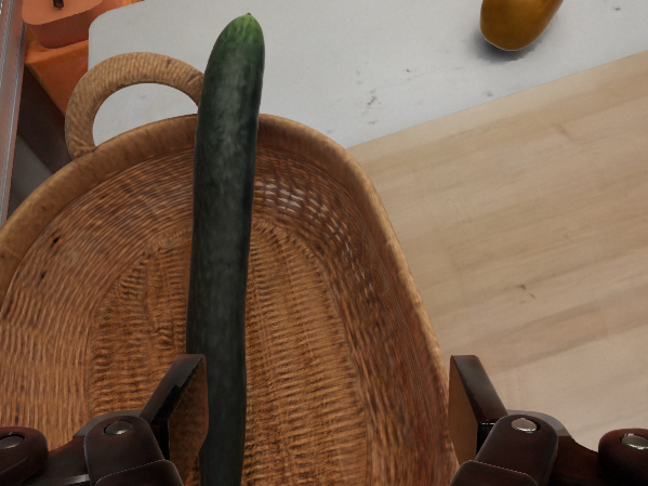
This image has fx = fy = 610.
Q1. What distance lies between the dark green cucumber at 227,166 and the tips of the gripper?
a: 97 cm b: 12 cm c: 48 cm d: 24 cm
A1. d

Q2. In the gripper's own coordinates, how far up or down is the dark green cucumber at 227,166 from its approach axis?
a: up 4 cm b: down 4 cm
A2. a

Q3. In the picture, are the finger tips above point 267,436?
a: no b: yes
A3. b

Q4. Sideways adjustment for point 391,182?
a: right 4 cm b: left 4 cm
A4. a

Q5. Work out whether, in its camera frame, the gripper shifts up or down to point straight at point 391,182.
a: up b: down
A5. a

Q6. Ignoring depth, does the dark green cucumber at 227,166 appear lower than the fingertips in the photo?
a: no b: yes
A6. a

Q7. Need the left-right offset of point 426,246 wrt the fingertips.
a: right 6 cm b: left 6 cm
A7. a

